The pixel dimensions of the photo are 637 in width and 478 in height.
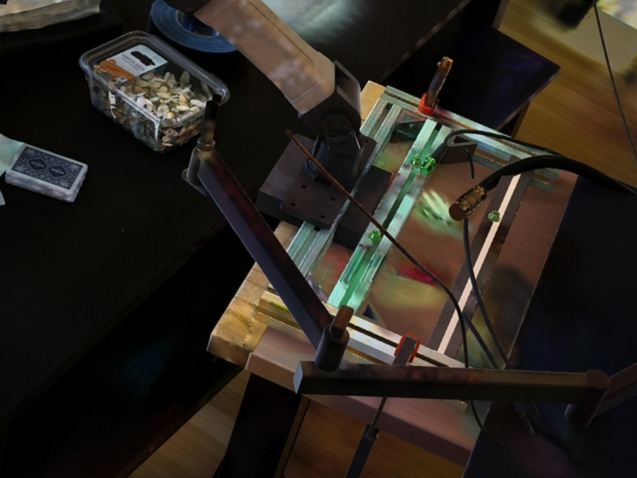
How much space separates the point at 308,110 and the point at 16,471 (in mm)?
611

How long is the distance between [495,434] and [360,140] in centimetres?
42.5

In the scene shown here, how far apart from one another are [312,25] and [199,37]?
24.6cm

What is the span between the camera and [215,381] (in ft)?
7.245

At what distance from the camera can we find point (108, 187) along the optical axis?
2.007 metres

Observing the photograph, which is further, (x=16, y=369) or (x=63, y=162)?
(x=63, y=162)

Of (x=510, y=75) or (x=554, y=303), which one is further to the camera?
(x=510, y=75)

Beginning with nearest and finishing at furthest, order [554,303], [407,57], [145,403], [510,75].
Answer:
[554,303]
[145,403]
[407,57]
[510,75]

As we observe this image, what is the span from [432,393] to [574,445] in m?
0.508

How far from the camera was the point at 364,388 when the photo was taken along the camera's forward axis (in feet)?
4.233

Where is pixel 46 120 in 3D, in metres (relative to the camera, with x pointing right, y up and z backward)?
(-0.366, 0.159, -2.075)

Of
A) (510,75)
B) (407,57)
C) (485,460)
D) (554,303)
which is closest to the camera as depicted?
(485,460)

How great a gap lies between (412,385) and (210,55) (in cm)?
101.0

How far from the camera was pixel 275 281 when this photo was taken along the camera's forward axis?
1.316m

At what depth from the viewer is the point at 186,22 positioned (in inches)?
87.90

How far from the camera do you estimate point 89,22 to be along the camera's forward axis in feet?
7.210

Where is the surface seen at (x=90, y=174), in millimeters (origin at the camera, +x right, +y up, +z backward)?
(-298, 85, -2017)

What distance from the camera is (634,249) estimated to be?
6.757ft

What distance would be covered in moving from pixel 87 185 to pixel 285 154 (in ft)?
0.855

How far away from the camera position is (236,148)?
2.130 m

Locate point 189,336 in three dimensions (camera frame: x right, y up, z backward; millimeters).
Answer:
(-190, -143, -2259)

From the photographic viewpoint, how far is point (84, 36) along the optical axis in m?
2.189

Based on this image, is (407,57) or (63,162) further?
(407,57)
